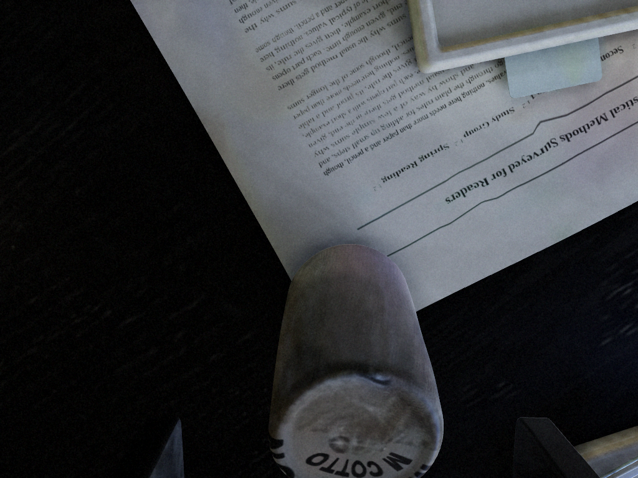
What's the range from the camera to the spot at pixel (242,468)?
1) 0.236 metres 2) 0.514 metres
1
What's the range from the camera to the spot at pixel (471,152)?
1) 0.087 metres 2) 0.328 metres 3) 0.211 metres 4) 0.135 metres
3
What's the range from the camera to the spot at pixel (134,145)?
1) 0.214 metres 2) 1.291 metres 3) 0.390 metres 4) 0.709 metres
1
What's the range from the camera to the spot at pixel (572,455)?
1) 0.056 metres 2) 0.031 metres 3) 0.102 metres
3
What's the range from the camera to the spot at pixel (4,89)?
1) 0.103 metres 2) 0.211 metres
2
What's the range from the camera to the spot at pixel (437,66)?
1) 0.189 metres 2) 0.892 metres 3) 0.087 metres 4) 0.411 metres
1
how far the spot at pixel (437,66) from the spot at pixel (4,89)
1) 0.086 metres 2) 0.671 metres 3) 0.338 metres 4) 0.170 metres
4
